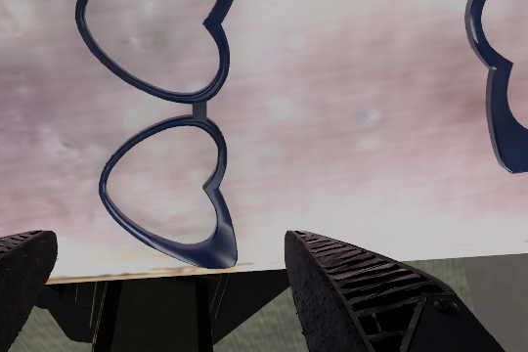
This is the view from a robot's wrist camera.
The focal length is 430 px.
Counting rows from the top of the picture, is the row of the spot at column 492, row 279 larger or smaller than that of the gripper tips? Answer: larger
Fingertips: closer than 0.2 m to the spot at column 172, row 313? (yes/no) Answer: no
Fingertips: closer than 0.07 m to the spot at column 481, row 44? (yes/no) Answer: no
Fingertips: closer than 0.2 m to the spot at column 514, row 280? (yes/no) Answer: no
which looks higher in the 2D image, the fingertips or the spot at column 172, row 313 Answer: the fingertips
